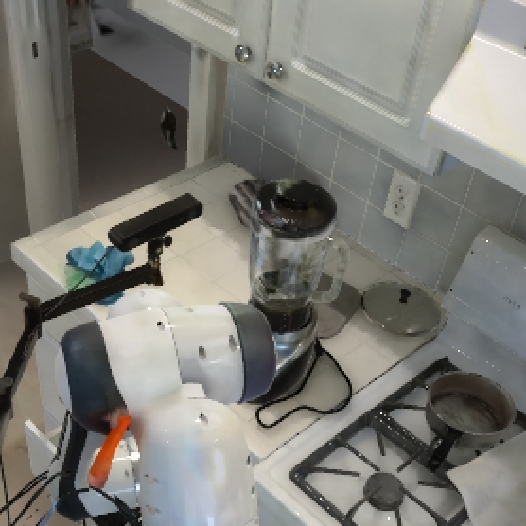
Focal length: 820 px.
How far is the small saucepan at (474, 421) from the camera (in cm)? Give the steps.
True span ≈ 15.9 cm
Endpoints: (425, 421), (514, 421)
Apparent span = 514 − 425 = 89 px
Depth = focal length × true span ÷ apparent span = 820 × 15.9 ÷ 89 = 146.5 cm
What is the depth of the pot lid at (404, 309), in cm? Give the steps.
True span ≈ 16.2 cm
Endpoints: (363, 309), (438, 309)
Apparent span = 438 − 363 = 75 px
Depth = focal length × true span ÷ apparent span = 820 × 16.2 ÷ 75 = 177.1 cm
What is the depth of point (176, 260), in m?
1.799
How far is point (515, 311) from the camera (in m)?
1.513
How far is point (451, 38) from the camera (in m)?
1.150
